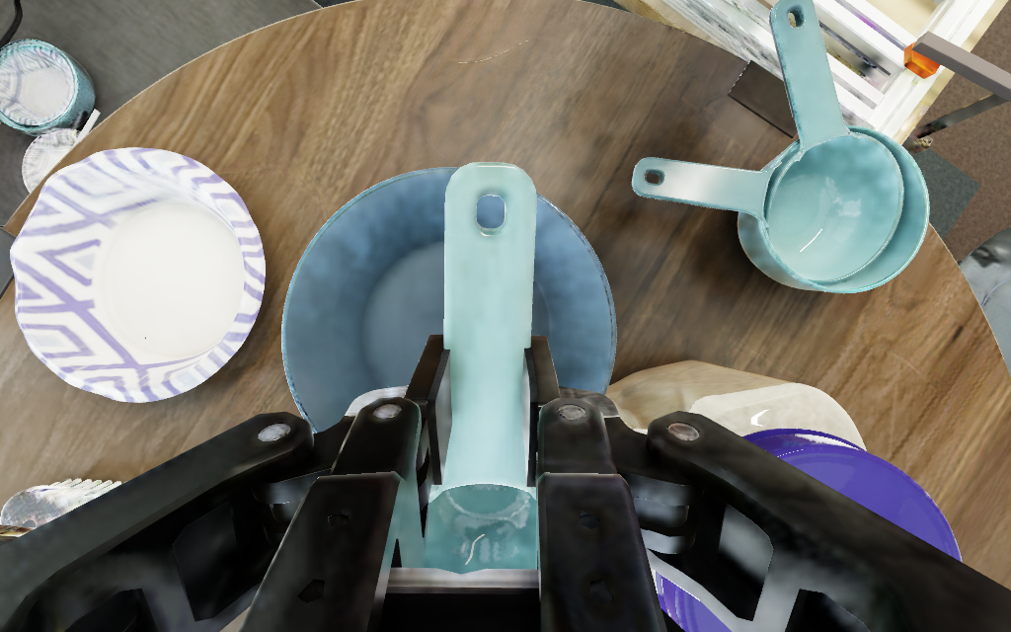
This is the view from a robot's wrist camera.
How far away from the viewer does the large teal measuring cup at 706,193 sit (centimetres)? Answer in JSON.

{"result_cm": 24.4}

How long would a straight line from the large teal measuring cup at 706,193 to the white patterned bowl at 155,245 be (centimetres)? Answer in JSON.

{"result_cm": 34.9}

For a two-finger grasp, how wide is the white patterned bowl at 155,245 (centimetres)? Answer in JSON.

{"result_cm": 14.4}

